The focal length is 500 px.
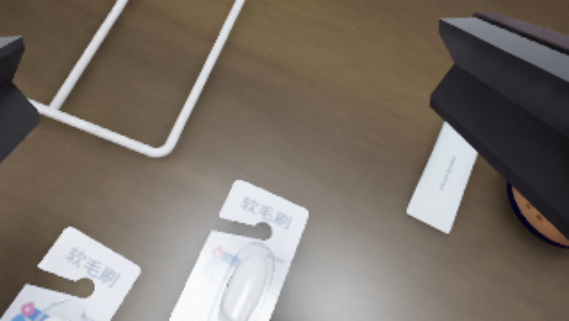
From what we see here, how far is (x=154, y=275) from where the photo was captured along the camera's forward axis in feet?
0.762

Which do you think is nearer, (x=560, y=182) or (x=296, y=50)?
(x=560, y=182)

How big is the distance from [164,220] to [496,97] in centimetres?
18.1

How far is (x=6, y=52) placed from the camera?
0.096m

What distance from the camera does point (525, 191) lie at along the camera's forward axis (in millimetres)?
81

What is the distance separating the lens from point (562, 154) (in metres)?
0.077

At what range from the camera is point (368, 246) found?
25.8 centimetres

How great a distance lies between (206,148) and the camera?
262mm

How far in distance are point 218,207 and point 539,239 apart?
16.9 centimetres

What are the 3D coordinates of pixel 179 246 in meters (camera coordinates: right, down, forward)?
(-0.051, 0.042, 0.240)

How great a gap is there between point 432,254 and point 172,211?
0.133 meters

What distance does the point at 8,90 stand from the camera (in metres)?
0.104

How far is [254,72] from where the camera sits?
28.6 centimetres

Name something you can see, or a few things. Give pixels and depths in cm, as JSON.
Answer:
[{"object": "white wire rack", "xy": [56, 106], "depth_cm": 25.0}, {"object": "white strip packet", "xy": [443, 200], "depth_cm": 27.2}]

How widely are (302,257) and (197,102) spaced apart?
10.0cm

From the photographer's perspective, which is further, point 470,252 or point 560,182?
point 470,252

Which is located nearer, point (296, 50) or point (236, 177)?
point (236, 177)

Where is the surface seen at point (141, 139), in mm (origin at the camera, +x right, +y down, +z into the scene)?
(-75, -11, 257)
